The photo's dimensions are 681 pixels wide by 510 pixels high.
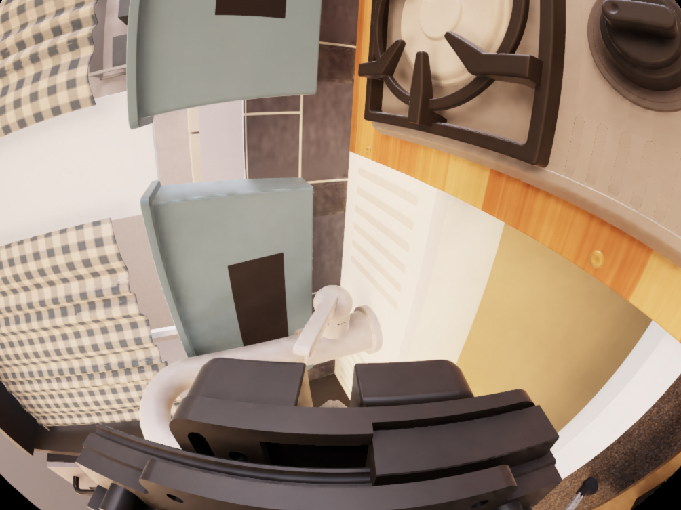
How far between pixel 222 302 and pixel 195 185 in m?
0.099

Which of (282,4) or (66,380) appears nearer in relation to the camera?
(282,4)

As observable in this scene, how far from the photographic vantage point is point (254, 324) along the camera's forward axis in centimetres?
25.9

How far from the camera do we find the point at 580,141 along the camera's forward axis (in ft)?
0.243

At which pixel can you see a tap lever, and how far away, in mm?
(340, 305), 233 mm

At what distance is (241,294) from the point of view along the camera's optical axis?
0.778 feet

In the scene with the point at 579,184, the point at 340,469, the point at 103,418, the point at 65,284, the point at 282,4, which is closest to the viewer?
the point at 340,469

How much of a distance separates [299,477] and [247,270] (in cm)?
20.9

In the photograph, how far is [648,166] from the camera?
0.052 m

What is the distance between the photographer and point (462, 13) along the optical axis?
0.095 metres

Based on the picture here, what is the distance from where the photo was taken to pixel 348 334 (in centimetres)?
25.8

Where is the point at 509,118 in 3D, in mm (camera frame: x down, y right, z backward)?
(-59, 72, -101)

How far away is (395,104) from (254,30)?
108mm

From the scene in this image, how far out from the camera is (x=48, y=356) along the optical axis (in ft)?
0.620

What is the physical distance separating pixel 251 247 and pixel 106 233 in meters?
0.127

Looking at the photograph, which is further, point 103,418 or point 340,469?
point 103,418

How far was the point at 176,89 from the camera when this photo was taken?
5.51 inches

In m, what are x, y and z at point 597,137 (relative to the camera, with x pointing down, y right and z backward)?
(-0.041, 0.090, -0.068)
